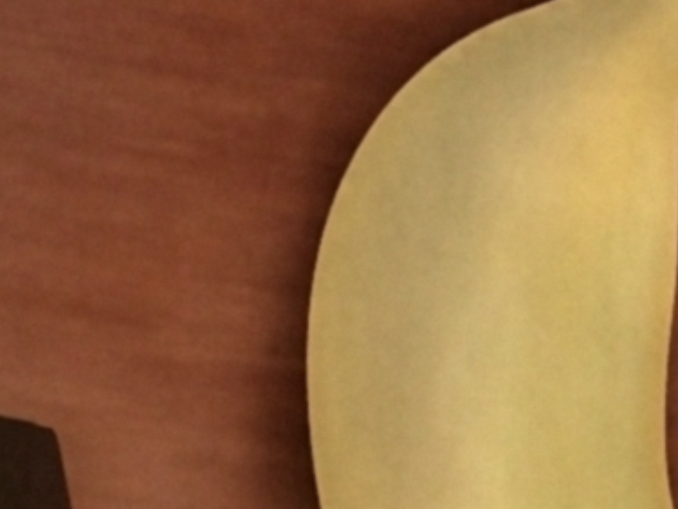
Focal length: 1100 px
Prompt: The surface at (320,423) vs the surface at (354,11), which is nearer the lens?
Response: the surface at (320,423)

Prompt: Find the distance between the surface at (439,266) and the camera. (Unit: inches)
Response: 3.6 in

Prompt: I'm wondering how far the surface at (475,425) is from the surface at (320,423). (Unit: inches)
Response: 0.6 in

Prompt: Depth reading at the surface at (350,432) (inches)?
Response: 3.7 in

Prompt: Along the viewing direction, how far away is the surface at (549,443) (inches)?
Response: 3.5 in

Prompt: Give me the depth of the surface at (282,423). (Unit: inches)
Response: 4.7 in

Prompt: depth of the surface at (475,425)
(Unit: inches)
Response: 3.5 in

